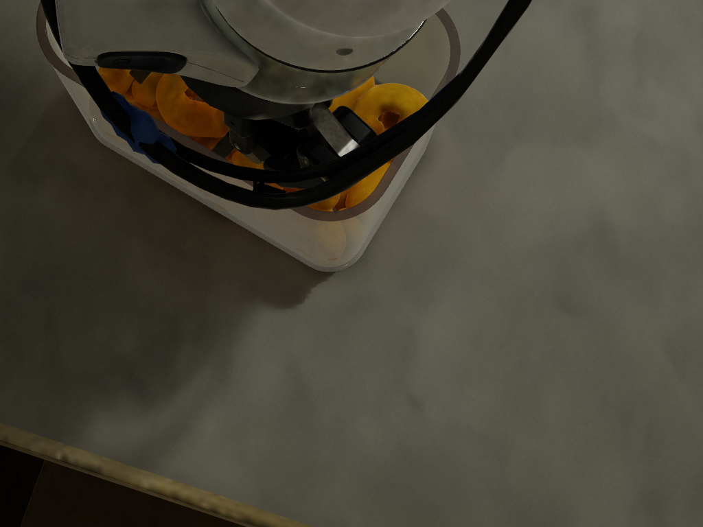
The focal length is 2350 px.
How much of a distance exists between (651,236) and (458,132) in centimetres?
10.1

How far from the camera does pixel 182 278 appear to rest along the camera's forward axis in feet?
3.517

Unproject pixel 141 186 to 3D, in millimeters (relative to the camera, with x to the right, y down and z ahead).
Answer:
(-96, -36, 1079)

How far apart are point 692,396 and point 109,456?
0.265 m

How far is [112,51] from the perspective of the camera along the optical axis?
31.97 inches

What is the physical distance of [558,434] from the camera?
1.061m

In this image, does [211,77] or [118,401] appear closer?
[211,77]

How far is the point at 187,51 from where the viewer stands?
2.654 ft

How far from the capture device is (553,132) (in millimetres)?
1086

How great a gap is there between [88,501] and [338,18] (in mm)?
665

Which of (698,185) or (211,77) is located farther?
(698,185)

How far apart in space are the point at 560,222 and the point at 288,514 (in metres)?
0.183

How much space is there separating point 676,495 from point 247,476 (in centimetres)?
19.3

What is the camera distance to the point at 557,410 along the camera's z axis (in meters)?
1.063

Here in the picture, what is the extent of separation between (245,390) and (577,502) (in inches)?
6.22

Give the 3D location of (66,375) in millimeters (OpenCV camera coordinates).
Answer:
(-129, 51, 1063)

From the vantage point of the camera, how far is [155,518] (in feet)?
4.449

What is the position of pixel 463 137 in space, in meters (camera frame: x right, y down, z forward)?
(0.052, -0.058, 1.085)

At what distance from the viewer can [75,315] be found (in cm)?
106.8

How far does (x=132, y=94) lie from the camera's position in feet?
3.508

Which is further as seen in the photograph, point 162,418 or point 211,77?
point 162,418
